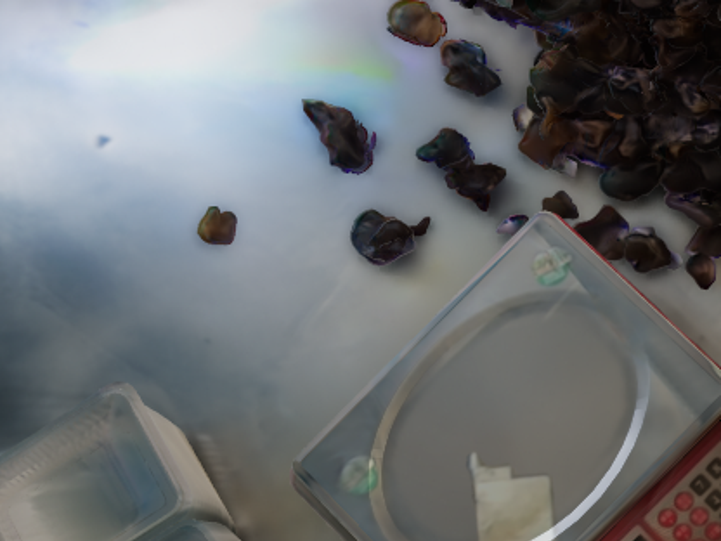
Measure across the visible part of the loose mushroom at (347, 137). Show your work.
Physical span ≈ 6.9 cm
Edges: (330, 104), (364, 171)
Span in pixels = √((364 - 330)² + (171 - 104)²) = 75 px
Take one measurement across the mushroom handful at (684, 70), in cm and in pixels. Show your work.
Physical span ≈ 7.9 cm
Edges: (684, 19), (684, 116)
Span in pixels = 116 - 19 = 97 px
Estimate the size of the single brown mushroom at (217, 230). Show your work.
Physical span ≈ 3.3 cm
Edges: (217, 206), (217, 244)
Span in pixels = 244 - 206 = 38 px
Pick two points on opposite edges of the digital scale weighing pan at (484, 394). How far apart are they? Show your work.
Physical span ≈ 22.2 cm
Edges: (415, 336), (610, 528)
Span in pixels = √((610 - 415)² + (528 - 336)²) = 274 px
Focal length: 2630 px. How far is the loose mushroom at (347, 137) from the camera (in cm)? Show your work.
Distance = focal length · physical span / span in pixels = 2630 · 6.9 / 75 = 242.0 cm
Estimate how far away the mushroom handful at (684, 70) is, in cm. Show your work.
Distance = focal length · physical span / span in pixels = 2630 · 7.9 / 97 = 214.2 cm
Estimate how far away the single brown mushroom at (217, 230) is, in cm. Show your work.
Distance = focal length · physical span / span in pixels = 2630 · 3.3 / 38 = 228.4 cm
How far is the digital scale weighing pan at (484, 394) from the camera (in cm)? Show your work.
Distance = focal length · physical span / span in pixels = 2630 · 22.2 / 274 = 213.1 cm
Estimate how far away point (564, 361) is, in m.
2.060
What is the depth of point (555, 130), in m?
2.214
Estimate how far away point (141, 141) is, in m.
2.348
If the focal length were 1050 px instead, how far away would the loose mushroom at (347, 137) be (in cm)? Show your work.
Distance = focal length · physical span / span in pixels = 1050 · 6.9 / 75 = 96.6 cm
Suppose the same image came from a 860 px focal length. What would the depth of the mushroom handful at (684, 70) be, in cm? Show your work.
Distance = focal length · physical span / span in pixels = 860 · 7.9 / 97 = 70.0 cm
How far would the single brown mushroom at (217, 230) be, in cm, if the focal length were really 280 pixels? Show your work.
Distance = focal length · physical span / span in pixels = 280 · 3.3 / 38 = 24.3 cm
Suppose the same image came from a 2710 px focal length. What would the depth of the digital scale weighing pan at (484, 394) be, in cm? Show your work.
Distance = focal length · physical span / span in pixels = 2710 · 22.2 / 274 = 219.6 cm
